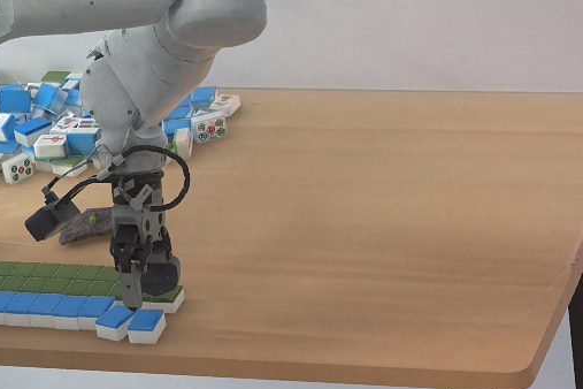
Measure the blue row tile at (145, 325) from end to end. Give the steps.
Physical span ≈ 4.4 cm
Edge pixels: (128, 325), (164, 327)
Span in the image = √((164 − 128)² + (327 − 325)²) = 36 px
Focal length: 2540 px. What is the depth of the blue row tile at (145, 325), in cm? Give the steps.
Distance from the camera = focal length × physical span / span in the image = 2540 × 4.4 / 36 = 310.4 cm
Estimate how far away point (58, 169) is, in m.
3.326
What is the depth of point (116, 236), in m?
2.843
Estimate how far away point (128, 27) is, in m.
2.539
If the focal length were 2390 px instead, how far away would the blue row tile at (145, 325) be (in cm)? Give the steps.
Distance from the camera = focal length × physical span / span in the image = 2390 × 4.4 / 36 = 292.1 cm
